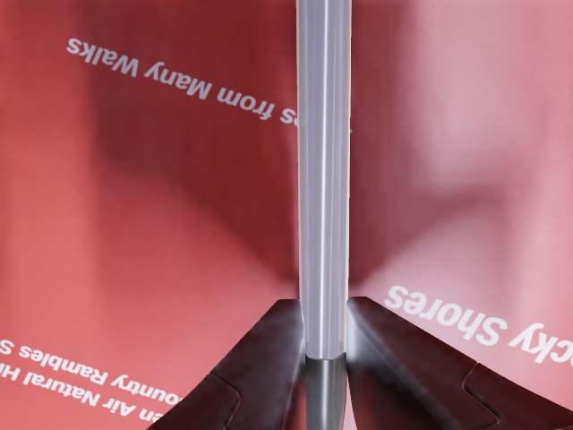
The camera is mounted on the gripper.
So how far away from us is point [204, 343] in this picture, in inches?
5.0 inches.
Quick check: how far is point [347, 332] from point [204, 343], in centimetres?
3.6 centimetres.
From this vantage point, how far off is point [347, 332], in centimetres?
10.4 centimetres.
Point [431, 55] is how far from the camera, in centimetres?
10.8 centimetres.
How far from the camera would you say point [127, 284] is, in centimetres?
12.4 centimetres.
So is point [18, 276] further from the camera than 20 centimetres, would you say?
No.
